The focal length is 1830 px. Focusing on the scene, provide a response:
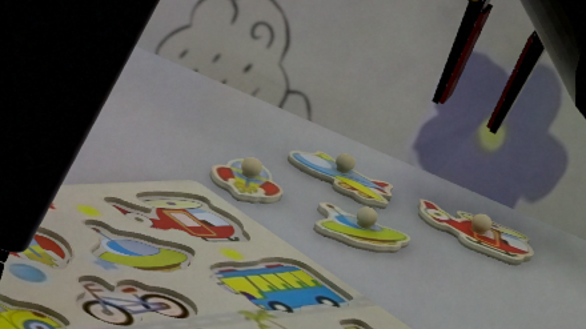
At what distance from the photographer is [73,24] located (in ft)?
1.656

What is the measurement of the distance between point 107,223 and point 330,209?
0.634ft

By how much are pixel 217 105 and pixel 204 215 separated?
0.227m

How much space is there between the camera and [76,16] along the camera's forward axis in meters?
0.504

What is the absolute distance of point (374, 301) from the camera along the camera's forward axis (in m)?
1.032

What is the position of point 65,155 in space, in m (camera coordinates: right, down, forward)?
(-0.064, -0.003, 0.521)

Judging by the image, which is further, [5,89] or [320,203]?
[320,203]

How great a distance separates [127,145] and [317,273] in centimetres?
17.5

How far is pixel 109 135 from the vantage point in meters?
1.142

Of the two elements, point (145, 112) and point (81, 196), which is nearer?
point (81, 196)

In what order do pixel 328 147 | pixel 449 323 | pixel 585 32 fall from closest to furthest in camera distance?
pixel 585 32 < pixel 449 323 < pixel 328 147

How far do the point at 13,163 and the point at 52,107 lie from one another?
0.79 inches

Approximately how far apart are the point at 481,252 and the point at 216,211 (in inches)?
7.69

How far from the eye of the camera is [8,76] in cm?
50.8

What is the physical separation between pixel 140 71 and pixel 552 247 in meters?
0.312

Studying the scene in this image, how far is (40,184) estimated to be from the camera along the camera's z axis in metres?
0.522

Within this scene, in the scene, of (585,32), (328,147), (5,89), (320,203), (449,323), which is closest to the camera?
(585,32)

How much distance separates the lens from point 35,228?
0.531m

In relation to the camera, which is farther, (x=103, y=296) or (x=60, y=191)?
(x=60, y=191)

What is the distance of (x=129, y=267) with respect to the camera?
3.095 feet

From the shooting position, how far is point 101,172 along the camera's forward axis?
1.077 meters

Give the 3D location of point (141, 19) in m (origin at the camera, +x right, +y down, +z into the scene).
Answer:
(-0.042, -0.040, 0.509)

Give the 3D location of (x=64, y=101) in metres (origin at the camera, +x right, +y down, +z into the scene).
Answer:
(-0.064, -0.018, 0.513)
